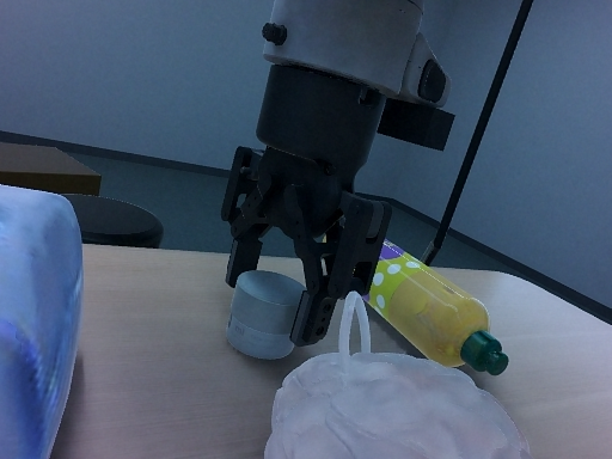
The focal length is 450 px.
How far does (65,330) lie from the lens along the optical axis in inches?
7.32

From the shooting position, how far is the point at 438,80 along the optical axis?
11.82 inches

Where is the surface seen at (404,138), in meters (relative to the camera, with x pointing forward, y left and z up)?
(0.305, -0.066, 0.061)

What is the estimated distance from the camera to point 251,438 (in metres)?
0.242

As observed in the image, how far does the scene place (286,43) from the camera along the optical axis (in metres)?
0.249

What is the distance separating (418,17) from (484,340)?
0.227 metres

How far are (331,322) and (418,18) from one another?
0.248m

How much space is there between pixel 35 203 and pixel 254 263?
0.559 feet

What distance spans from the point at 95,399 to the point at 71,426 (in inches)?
0.82

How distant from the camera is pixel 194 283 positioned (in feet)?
1.298

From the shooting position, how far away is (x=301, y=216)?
0.276 meters

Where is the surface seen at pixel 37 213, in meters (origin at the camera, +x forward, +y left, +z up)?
(0.204, 0.120, 0.007)

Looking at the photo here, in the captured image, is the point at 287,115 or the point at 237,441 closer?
the point at 237,441

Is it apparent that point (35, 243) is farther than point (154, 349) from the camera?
No

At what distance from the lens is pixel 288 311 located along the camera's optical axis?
0.304 metres

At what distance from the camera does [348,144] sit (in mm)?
263

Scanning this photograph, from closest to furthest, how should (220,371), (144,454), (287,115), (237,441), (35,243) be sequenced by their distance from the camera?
(35,243) → (144,454) → (237,441) → (287,115) → (220,371)

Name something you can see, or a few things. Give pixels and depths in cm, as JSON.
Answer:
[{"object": "jar", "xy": [251, 346], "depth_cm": 30.9}]
